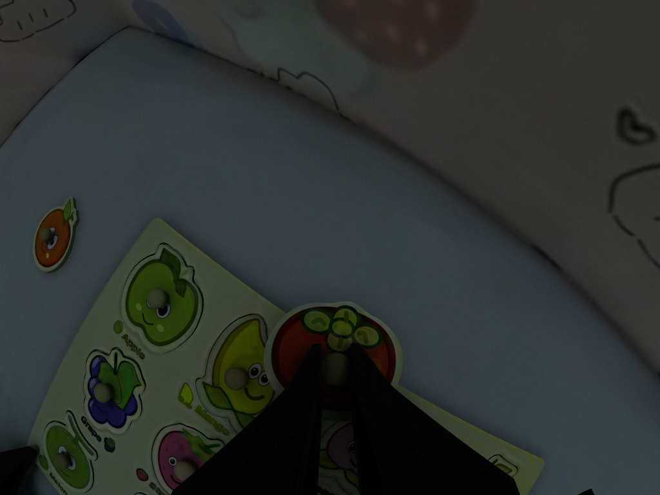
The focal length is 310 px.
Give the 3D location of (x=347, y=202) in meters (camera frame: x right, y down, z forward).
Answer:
(0.011, -0.028, 0.188)

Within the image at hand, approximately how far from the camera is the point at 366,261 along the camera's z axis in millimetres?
176

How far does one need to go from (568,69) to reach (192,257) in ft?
0.641

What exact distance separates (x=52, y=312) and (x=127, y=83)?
22.8 cm

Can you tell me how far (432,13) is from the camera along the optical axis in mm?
82

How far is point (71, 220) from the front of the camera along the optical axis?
0.588 ft

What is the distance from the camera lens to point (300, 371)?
0.081 metres

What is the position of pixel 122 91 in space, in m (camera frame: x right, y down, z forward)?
(-0.207, -0.155, 0.230)

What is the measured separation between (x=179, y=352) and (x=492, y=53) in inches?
7.85

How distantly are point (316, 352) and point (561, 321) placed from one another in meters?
0.174

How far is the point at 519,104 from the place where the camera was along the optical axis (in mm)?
93

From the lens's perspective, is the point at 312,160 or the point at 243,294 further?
the point at 312,160

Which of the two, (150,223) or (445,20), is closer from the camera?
(445,20)

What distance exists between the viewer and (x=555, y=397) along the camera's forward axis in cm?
14.5

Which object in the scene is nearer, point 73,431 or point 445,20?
point 445,20

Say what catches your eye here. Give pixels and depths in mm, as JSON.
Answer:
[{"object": "wooden fruit puzzle board", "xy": [184, 405], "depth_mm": 140}, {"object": "green apple", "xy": [165, 276], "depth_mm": 163}]

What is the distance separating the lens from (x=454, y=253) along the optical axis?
0.583ft

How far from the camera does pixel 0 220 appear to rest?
0.185 meters
